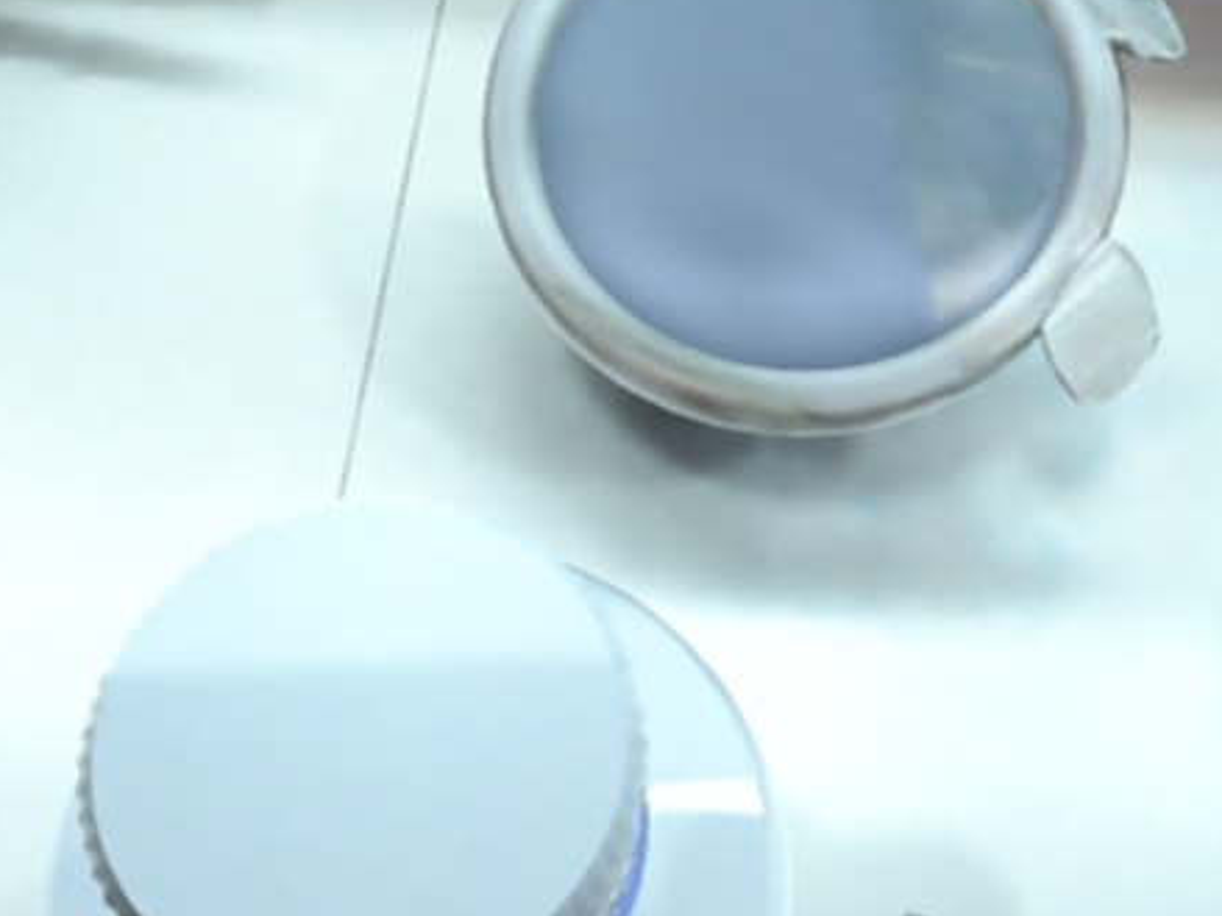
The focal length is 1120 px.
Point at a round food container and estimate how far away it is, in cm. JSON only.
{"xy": [833, 43], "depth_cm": 29.0}
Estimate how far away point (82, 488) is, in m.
0.326
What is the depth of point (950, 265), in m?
0.278
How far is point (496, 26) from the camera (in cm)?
41.9
